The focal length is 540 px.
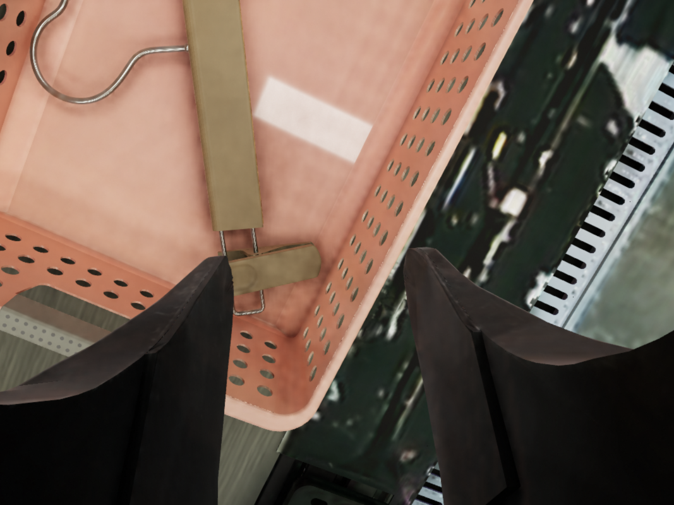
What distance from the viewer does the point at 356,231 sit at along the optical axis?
0.296 meters

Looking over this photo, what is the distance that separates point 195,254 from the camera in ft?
1.031

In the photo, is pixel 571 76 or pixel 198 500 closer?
pixel 198 500

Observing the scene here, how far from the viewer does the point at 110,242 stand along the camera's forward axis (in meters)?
0.309

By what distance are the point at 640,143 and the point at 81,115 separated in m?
0.327

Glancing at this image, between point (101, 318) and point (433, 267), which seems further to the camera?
point (101, 318)

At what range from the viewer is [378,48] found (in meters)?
0.294

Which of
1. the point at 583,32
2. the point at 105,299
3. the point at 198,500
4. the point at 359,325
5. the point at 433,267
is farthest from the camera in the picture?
the point at 583,32

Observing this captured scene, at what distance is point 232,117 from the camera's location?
27.7 centimetres

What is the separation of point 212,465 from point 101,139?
23.0cm

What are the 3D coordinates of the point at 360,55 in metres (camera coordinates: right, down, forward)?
(0.013, -0.106, 0.295)

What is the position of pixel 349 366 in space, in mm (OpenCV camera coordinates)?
(7, 71, 339)

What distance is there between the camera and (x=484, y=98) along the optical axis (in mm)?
305

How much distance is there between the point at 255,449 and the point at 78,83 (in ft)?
0.796

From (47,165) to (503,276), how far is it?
0.270 metres

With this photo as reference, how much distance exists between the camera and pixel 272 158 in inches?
11.98

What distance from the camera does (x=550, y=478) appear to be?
63mm
